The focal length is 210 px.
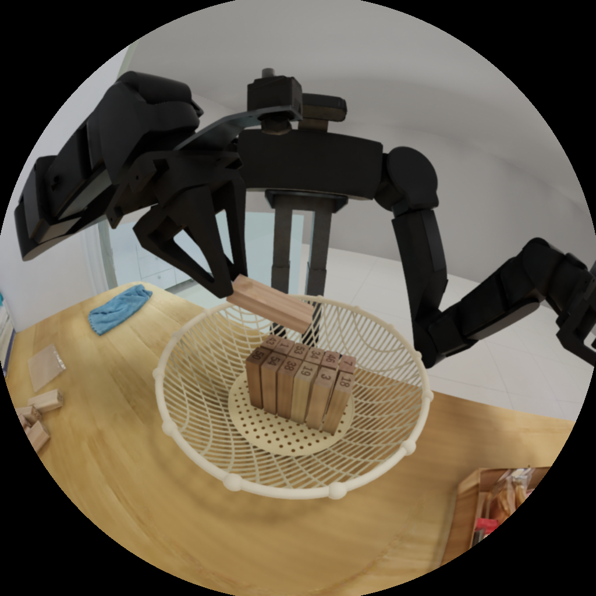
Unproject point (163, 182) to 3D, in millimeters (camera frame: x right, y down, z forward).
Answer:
(-72, -62, 84)

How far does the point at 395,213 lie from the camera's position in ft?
1.220

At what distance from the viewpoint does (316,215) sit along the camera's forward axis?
1.536 feet

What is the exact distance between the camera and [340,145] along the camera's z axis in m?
0.294

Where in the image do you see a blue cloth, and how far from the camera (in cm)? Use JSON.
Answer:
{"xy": [110, 320], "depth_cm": 28.4}

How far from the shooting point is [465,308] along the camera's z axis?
0.283m

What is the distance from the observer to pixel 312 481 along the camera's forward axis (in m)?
0.096

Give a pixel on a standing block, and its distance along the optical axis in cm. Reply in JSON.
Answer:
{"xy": [335, 404], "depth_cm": 15.2}

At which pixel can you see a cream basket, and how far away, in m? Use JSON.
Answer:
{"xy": [258, 428], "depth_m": 0.171}

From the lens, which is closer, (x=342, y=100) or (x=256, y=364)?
(x=256, y=364)

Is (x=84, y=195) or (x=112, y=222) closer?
(x=112, y=222)

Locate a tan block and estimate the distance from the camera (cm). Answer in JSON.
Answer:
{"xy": [282, 315], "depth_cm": 15.3}

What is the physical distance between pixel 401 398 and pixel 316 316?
0.158 meters

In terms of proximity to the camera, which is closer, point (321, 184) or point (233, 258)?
point (233, 258)

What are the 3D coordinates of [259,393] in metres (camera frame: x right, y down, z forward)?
(-0.036, 0.089, 0.180)

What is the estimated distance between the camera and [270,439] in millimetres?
162

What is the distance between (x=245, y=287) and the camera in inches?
6.09

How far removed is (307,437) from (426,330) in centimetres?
34.3

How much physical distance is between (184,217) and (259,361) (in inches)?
4.88

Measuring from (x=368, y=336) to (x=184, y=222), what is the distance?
0.228 meters

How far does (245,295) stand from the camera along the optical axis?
0.488 feet
